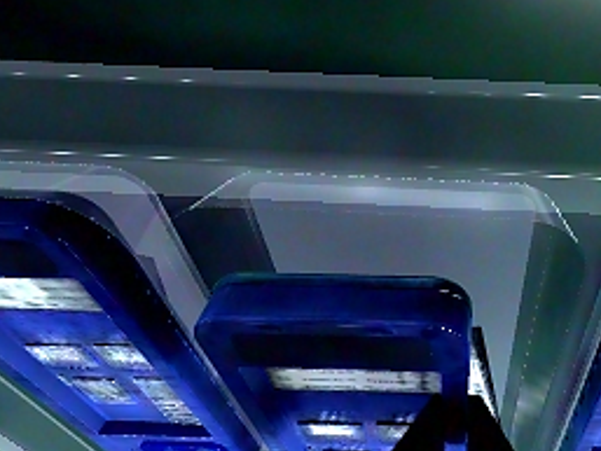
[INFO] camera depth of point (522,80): 79 millimeters
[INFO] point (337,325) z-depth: 85 millimeters
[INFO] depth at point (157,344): 143 millimeters
